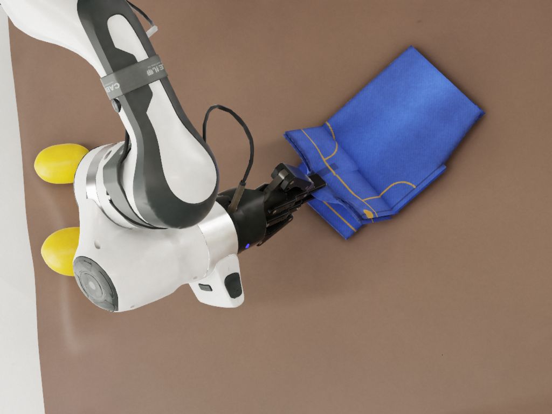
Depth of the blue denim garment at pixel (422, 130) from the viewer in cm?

150 cm

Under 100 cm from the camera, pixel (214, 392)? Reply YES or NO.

NO

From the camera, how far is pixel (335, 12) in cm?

161 cm

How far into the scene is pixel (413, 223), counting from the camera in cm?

149 cm

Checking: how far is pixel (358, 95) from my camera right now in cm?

154 cm

